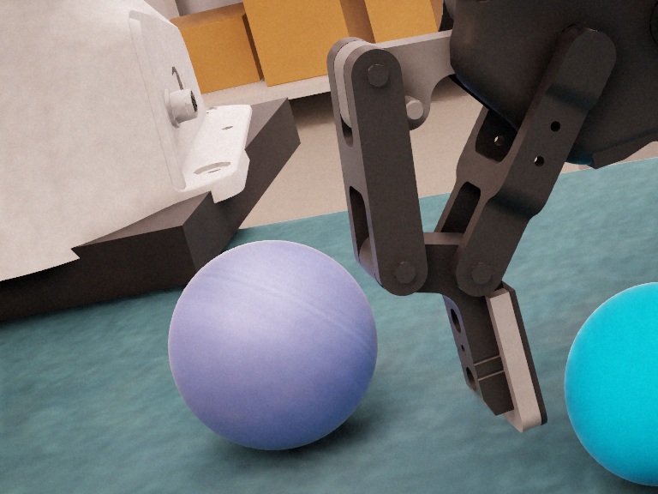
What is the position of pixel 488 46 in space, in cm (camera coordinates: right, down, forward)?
(3.7, -4.7, 43.8)

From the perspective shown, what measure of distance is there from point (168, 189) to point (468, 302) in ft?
1.176

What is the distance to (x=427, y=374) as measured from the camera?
605mm

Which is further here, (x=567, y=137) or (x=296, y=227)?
(x=296, y=227)

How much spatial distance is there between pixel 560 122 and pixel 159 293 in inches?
14.14

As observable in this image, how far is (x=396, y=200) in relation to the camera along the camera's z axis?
44.0 cm

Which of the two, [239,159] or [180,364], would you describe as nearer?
[180,364]

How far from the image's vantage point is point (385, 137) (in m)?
0.436

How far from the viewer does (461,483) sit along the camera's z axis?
51.9 centimetres

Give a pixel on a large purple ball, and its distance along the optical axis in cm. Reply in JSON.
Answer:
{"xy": [278, 380], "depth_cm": 54.1}

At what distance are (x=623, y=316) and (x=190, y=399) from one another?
0.488 ft

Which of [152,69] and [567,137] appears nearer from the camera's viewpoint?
[567,137]

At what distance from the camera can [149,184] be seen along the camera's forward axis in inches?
31.18

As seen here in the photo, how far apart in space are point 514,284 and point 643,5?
23.2 centimetres

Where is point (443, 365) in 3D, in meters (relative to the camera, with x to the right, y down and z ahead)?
(0.037, 0.038, 0.609)

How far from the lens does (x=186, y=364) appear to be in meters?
0.552

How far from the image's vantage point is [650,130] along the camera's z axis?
17.82 inches

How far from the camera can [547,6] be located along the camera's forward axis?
1.441 ft
